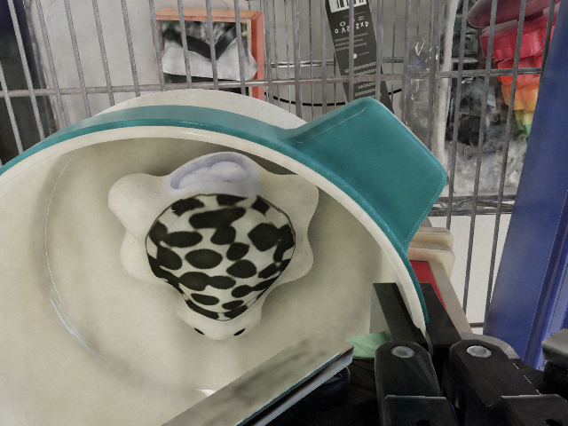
How much farther pixel <552, 217> is than pixel <130, 382> from the camera: 159 millimeters.
Looking through the camera, the white turtle toy at <224, 277> is about 173 millimeters away.
Of pixel <468, 233> and pixel <504, 0>, the lower depth value goes to pixel <504, 0>.
Taking depth into account, the white turtle toy at <224, 277> and pixel <10, 72> are 760 millimeters apart.
Measured from the camera, pixel <10, 72> is 808 millimeters away.
